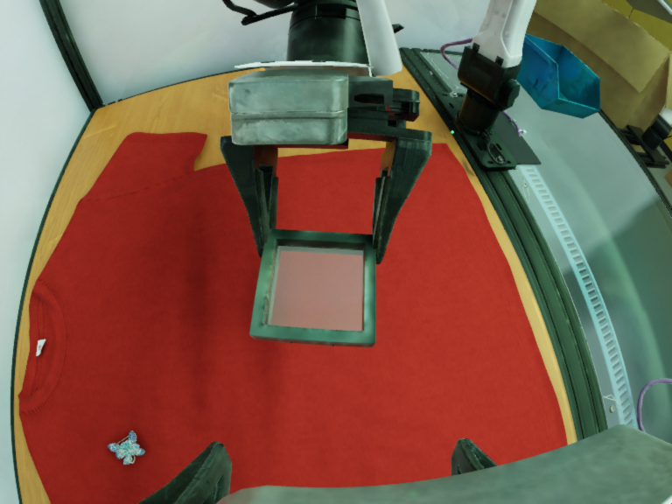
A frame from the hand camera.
Question: Measure the dark green box near <317, 266> to the brooch near <129, 445>, straight line. Measure in mm. Return JSON.
Answer: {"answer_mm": 271}

Question: In three-dimensional space, how far apart are the blue storage bin near <569, 87> and pixel <423, 474>? Measure in mm. Return JSON.
Answer: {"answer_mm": 860}

Question: Which one is more distant from the lens: pixel <420, 321> or the dark green box near <317, 266>? Return JSON.
Answer: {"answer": "pixel <420, 321>"}

Question: How far is pixel <552, 320> away from pixel <164, 498>? Measure in mm. Return JSON.
Answer: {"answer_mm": 405}

Question: Please tell me the depth of the brooch near <129, 445> as seen from the camera. Measure in mm. Return JSON.
Answer: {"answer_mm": 222}

Question: Tell me the distance between the camera and pixel <64, 311>. Measure in mm. Return JSON.
Answer: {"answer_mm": 291}

